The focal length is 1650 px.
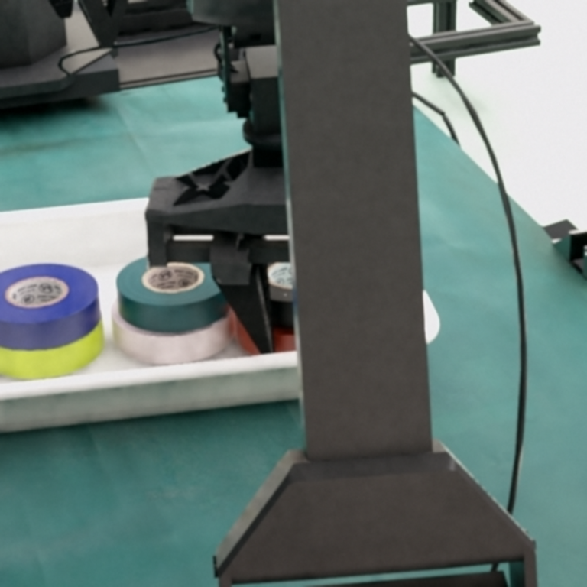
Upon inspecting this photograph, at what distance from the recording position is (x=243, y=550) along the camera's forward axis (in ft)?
1.70

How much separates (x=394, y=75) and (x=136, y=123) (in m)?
0.83

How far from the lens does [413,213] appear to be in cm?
51.5

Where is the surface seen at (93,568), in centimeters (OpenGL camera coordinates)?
(-10.0, -13.7, -82.6)

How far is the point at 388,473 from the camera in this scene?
20.39 inches

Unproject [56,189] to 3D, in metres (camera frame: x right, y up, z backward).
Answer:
(-0.175, 0.076, -1.220)

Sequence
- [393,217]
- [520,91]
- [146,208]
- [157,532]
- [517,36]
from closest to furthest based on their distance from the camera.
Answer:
[393,217] < [157,532] < [146,208] < [517,36] < [520,91]

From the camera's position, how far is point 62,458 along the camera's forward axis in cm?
91.2

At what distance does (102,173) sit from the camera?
1244 mm

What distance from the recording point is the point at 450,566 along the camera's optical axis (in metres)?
0.53

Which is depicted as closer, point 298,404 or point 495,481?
point 495,481

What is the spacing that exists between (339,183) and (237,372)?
410 mm

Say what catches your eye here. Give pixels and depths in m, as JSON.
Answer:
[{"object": "cable", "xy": [439, 110], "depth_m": 1.310}, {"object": "blue tape", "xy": [68, 317], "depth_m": 0.968}, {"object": "white tape", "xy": [189, 345], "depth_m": 0.986}, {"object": "yellow tape", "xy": [43, 364], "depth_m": 0.975}]

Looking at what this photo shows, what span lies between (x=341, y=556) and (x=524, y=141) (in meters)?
1.02

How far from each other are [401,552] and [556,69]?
1.19 metres

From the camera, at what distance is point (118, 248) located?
43.12 inches

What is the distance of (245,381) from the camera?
93.7cm

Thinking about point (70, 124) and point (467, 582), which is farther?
point (70, 124)
